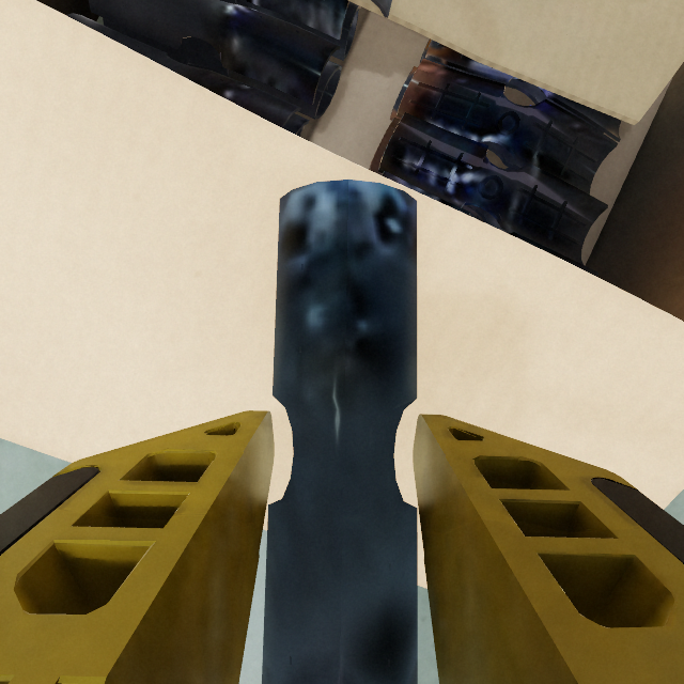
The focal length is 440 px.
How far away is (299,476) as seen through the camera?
91mm

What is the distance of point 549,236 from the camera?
0.232 metres

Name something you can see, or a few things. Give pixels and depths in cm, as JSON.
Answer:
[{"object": "housing", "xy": [351, 348], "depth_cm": 9.2}]

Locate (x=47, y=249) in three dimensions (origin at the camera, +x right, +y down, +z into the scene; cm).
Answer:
(-9.2, -2.9, 13.8)

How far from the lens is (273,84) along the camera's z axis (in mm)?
227

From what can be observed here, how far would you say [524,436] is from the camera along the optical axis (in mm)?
147

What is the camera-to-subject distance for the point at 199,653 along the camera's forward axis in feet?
0.182

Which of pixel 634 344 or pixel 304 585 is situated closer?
pixel 304 585

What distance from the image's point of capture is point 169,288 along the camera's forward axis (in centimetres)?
14.0

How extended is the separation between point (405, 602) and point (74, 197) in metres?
0.141

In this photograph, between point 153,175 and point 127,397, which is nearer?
point 153,175

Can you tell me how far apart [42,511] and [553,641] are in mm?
58

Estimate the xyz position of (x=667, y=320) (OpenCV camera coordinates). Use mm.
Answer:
(94, -6, 127)

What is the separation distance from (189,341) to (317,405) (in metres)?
0.071

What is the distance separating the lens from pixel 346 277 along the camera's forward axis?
94 millimetres

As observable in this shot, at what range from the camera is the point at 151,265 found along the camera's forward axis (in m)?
0.138

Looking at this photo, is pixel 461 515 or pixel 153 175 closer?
pixel 461 515

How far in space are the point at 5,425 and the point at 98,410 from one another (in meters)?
0.036
